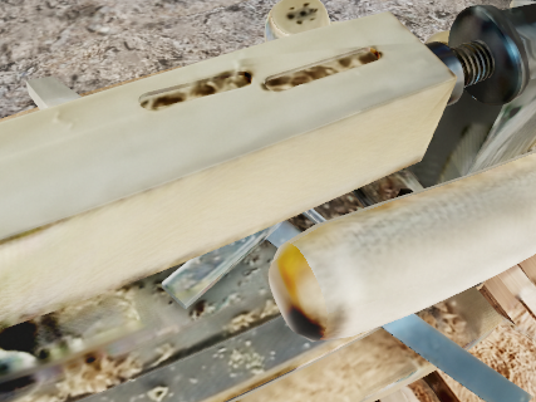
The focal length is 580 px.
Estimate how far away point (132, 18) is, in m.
1.962
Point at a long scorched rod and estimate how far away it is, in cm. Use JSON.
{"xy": [339, 292], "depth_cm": 13.1}
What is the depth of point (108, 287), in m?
0.278
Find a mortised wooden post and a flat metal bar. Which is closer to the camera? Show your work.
Mortised wooden post: pixel (28, 205), depth ≈ 22.9 cm
Flat metal bar: pixel (502, 391), depth ≈ 37.5 cm
Compare the depths: 22.9 < 37.5
Closer: mortised wooden post
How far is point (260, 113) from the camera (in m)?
0.282
